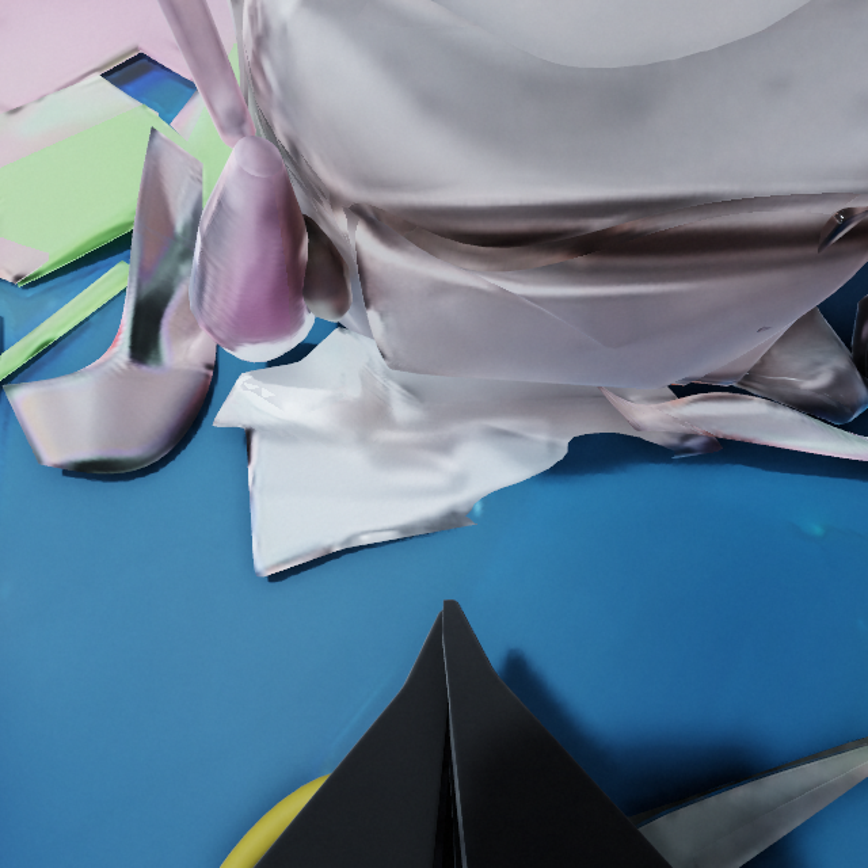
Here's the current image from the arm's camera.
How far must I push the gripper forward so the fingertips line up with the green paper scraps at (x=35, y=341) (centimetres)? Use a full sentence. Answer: Looking down the gripper's axis, the fingertips are behind the green paper scraps at (x=35, y=341) by 14.0 centimetres.
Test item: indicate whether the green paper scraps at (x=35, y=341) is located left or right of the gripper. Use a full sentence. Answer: Compared with the jaws, the green paper scraps at (x=35, y=341) is off to the left.
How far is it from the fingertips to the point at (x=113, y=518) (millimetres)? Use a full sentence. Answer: Measured at the fingertips, my distance to the point at (x=113, y=518) is 152 millimetres.
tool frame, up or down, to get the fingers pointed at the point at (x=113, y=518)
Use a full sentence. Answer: For pointing at the point at (x=113, y=518), the required vertical shift in the gripper's own frame is down.
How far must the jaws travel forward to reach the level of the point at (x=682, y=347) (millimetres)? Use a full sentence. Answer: For the fingertips to be even with the point at (x=682, y=347), the arm must advance 44 millimetres.
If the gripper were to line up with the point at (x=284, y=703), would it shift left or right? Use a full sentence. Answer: In the photo, the point at (x=284, y=703) is found to the left of the gripper.
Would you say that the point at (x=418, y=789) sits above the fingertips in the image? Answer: No.
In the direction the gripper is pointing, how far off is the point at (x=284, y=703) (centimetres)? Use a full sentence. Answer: Projected onto the approach axis, the distance from the fingertips to the point at (x=284, y=703) comes to 2.3 centimetres.
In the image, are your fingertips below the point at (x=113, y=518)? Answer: Yes.
